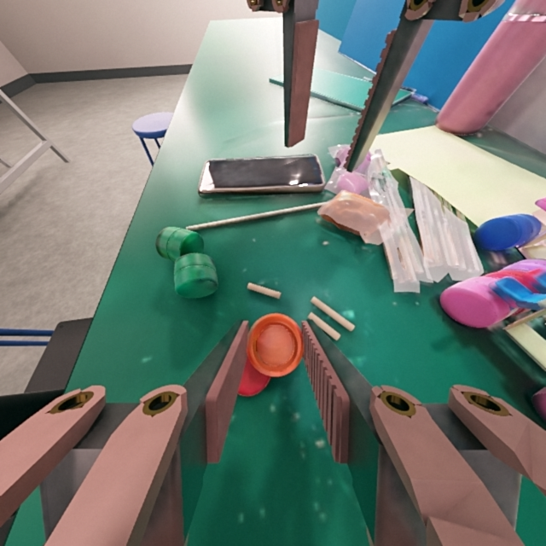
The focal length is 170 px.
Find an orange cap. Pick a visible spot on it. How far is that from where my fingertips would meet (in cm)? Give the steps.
Where the fingertips would meet: at (274, 338), depth ≈ 9.9 cm
Orange cap: at (275, 345), depth ≈ 10.5 cm
Forward = object depth − fingertip depth = 10.5 − 9.9 = 0.6 cm
Right of the fingertips ≈ 0.0 cm
Down from the fingertips ≈ 0.8 cm
Total distance = √(forward² + right² + down²) = √(0.6² + 0.0² + 0.8²) = 1.0 cm
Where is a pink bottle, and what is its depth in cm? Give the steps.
Location: (489, 79)
Edge pixels: (474, 60), (516, 89)
Span in the image = √((516 − 474)² + (89 − 60)²) = 51 px
Physical span ≈ 7.4 cm
Depth = focal length × physical span / span in the image = 170 × 7.4 / 51 = 24.7 cm
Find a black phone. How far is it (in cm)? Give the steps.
Location: (275, 179)
Edge pixels: (199, 179), (324, 172)
Span in the image = √((324 − 199)² + (179 − 172)²) = 125 px
Physical span ≈ 16.6 cm
Depth = focal length × physical span / span in the image = 170 × 16.6 / 125 = 22.6 cm
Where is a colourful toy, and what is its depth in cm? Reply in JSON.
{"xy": [501, 298], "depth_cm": 10.7}
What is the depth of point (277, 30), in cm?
89.3
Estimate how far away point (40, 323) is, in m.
0.889
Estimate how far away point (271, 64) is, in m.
0.543
